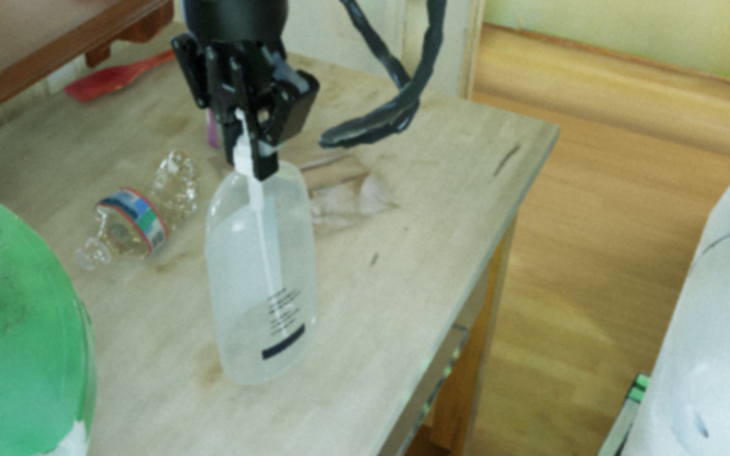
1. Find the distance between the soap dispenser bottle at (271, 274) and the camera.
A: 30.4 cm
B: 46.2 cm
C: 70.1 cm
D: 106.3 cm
C
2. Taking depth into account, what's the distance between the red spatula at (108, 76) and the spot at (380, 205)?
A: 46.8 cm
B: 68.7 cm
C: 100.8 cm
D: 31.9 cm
A
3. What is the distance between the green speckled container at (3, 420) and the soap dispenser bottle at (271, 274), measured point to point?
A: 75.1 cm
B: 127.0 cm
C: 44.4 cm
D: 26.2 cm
D
